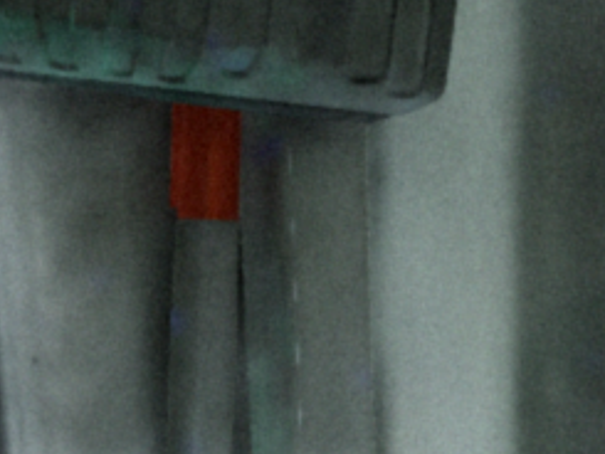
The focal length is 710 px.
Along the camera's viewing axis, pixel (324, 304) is 17.9 cm out.
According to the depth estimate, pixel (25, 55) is 12.5 cm from the camera.
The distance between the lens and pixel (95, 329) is 17.7 cm.
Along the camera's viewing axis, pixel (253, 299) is 19.2 cm out.
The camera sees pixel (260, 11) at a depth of 11.6 cm.
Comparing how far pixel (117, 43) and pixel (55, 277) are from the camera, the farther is pixel (55, 277).
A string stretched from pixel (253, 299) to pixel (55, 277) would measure 5.3 cm.
